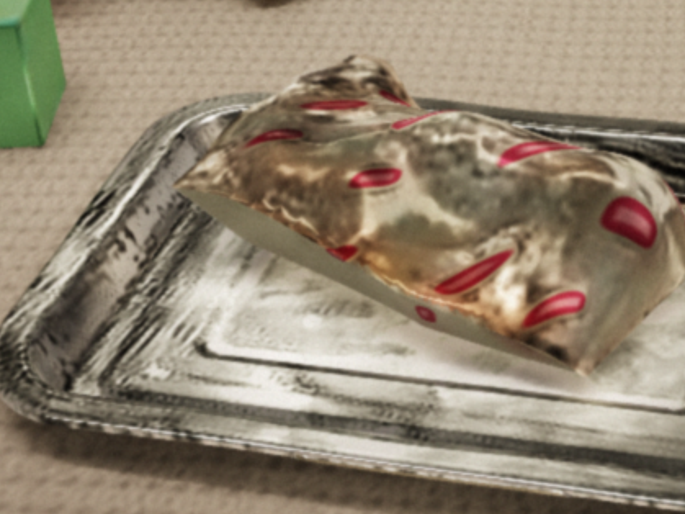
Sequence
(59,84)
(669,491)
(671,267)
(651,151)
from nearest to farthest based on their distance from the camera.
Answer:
(669,491) → (671,267) → (651,151) → (59,84)

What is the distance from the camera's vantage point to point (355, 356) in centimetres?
46.3

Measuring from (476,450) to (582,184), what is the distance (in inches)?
3.53

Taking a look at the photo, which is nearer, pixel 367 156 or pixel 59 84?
pixel 367 156

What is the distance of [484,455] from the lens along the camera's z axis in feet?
1.31

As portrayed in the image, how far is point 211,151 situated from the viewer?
495 millimetres

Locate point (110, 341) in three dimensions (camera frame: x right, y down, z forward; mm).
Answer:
(-71, 26, 479)

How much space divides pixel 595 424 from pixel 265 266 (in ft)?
0.43

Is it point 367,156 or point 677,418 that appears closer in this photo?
point 677,418

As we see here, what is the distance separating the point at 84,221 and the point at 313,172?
0.277ft

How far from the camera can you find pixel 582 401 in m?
0.44

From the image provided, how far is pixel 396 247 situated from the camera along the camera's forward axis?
0.46 metres

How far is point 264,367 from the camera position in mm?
461

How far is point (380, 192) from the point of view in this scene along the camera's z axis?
0.46 meters

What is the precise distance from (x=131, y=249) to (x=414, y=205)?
3.98 inches

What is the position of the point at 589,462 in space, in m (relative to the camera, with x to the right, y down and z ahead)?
(0.063, 0.053, 0.394)

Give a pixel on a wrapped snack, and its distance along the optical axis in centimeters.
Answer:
(512, 266), 44.4 centimeters

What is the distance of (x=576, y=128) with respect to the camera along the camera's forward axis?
530 millimetres
